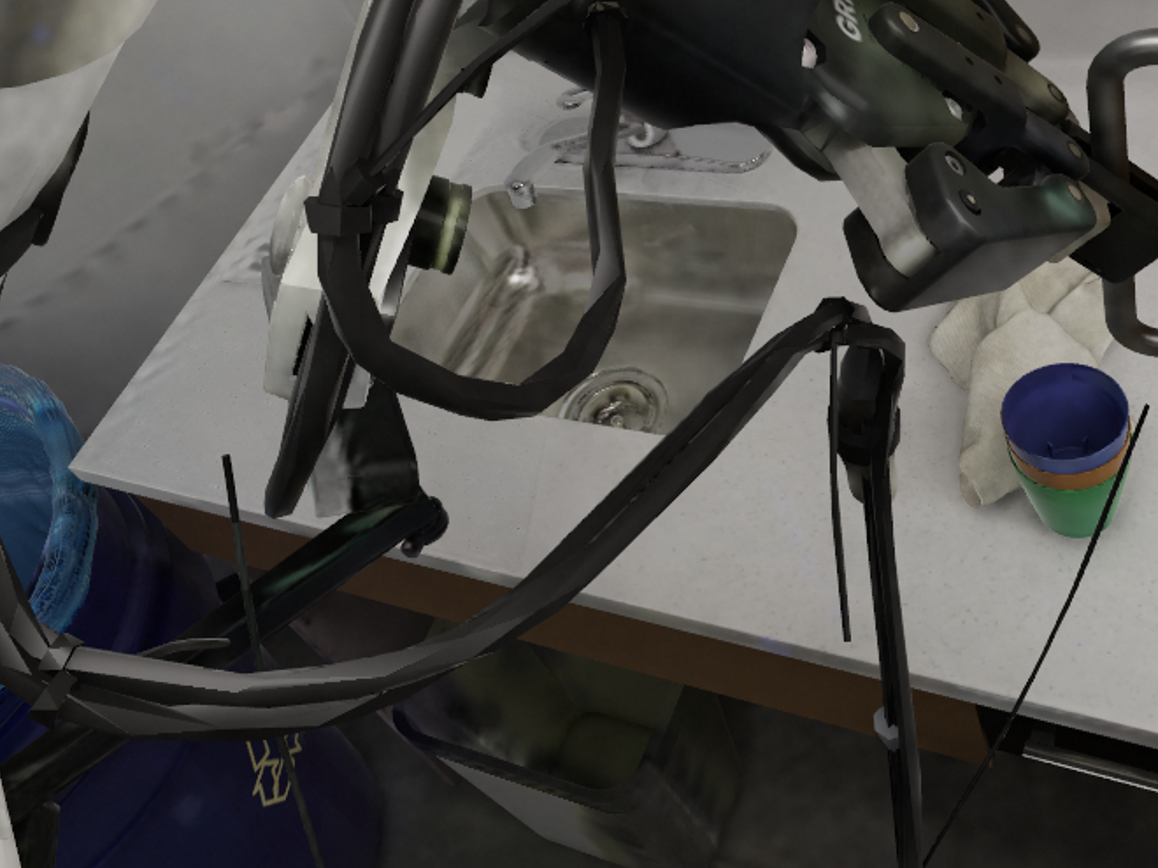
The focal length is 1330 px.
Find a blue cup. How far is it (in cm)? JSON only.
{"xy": [1060, 411], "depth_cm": 89.2}
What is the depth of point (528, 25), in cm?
13.8
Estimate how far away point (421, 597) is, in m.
1.242
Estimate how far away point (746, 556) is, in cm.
98.2
